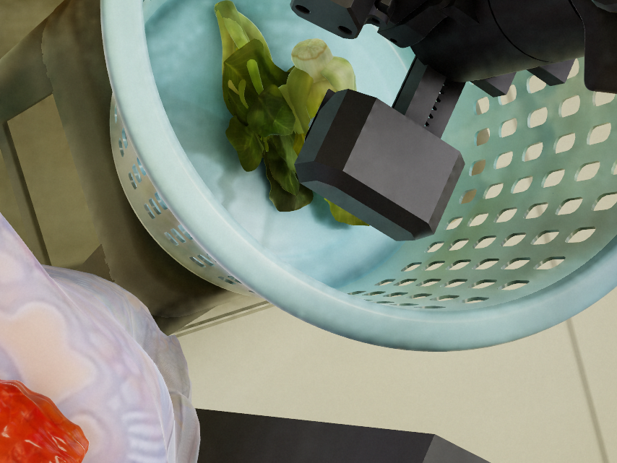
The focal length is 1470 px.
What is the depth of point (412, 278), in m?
0.787
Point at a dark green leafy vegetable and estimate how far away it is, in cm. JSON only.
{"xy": [244, 97], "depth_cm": 84.6}
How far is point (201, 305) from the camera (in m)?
0.899
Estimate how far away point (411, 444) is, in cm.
57.2
